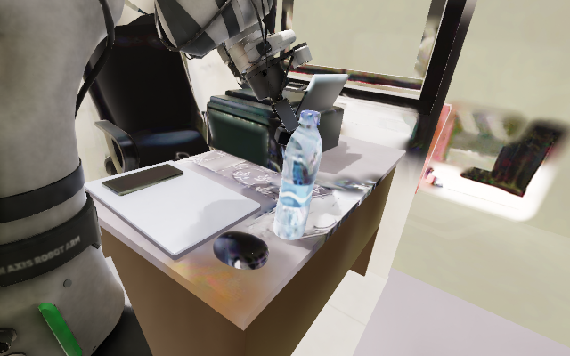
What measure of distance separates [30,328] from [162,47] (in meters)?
1.598

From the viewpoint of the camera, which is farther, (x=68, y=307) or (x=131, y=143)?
(x=131, y=143)

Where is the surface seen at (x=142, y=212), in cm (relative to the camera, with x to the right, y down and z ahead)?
(-26.9, 6.4, 53.2)

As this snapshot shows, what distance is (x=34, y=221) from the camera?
22.2cm

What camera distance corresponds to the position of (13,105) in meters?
0.199

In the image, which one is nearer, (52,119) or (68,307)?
(52,119)

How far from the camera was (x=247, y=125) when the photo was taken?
802 mm

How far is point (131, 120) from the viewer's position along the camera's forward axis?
4.410 feet

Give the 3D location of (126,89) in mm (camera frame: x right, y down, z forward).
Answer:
(-772, -430, 1374)

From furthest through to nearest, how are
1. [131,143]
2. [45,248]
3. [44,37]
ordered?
[131,143]
[45,248]
[44,37]

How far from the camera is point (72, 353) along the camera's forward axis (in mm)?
262

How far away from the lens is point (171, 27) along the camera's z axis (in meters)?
0.409

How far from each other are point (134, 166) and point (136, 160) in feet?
0.107

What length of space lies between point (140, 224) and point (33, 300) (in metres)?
0.271

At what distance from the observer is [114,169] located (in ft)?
4.403

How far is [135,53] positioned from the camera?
1441 millimetres

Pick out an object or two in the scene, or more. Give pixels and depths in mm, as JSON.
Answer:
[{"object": "black smartphone", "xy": [140, 178], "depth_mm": 638}, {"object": "thin rectangular slab", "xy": [152, 209], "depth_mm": 544}, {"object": "black computer mouse", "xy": [237, 242], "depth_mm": 450}, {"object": "water bottle", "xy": [302, 157], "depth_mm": 451}]

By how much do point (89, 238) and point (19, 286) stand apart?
58 millimetres
